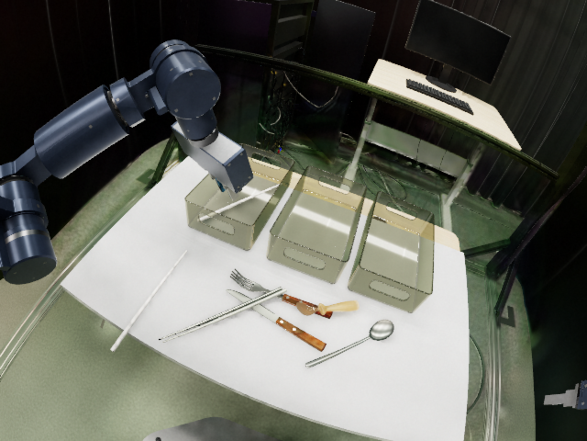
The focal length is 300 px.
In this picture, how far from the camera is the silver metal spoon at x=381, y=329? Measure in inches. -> About 20.7 inches
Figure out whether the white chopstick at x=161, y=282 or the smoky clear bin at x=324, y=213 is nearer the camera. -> The white chopstick
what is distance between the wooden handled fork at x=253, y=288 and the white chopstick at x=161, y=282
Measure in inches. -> About 6.8 inches
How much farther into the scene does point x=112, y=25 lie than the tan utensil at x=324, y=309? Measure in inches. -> About 22.6 inches
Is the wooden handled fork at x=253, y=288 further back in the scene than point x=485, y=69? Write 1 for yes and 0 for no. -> 0
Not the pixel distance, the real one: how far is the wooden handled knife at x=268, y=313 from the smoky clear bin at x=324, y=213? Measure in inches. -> About 12.0 inches
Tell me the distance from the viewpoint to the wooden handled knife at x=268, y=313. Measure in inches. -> About 20.2 inches
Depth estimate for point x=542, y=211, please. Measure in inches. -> About 44.1 inches
